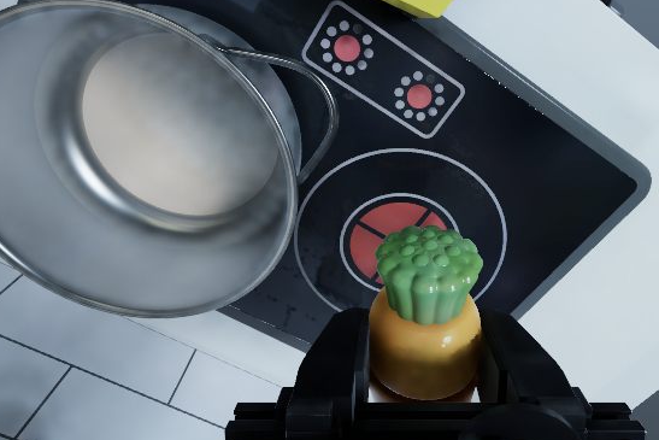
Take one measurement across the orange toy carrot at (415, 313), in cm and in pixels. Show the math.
Physical size ≈ 3.3 cm
Edge pixels: (369, 312), (479, 315)
Size in pixels = √((479 − 369)² + (315 − 312)²) = 110 px
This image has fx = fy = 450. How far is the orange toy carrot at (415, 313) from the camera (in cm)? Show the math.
Distance = focal length × physical size ÷ size in pixels = 450 × 3.3 ÷ 110 = 13.5 cm
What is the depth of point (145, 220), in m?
0.219
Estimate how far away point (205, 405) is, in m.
0.242
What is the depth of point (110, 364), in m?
0.230
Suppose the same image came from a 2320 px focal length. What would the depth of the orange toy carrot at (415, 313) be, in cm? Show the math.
Distance = focal length × physical size ÷ size in pixels = 2320 × 3.3 ÷ 110 = 69.6 cm
